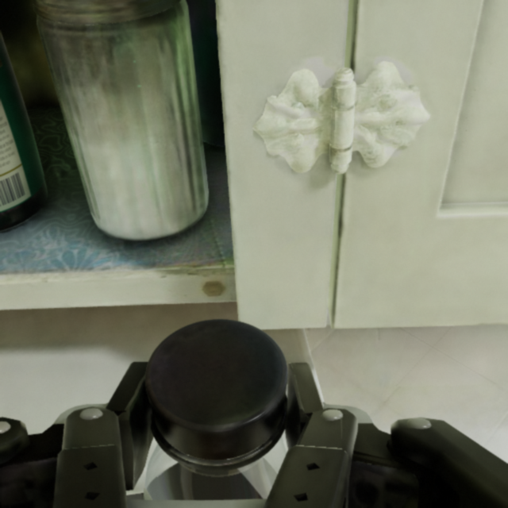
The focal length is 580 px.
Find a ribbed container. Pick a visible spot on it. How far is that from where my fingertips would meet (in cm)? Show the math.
Where the fingertips would meet: pixel (220, 390), depth ≈ 18.0 cm
Ribbed container: pixel (121, 82), depth ≈ 26.0 cm
Forward = object depth − fingertip depth = 26.0 − 18.0 = 8.0 cm
Right of the fingertips ≈ -4.9 cm
Down from the fingertips ≈ -11.9 cm
Straight-line distance = √(forward² + right² + down²) = √(8.0² + (-4.9)² + (-11.9)²) = 15.2 cm
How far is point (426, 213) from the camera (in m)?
0.253
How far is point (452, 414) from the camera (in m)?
0.651
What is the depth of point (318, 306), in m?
0.290
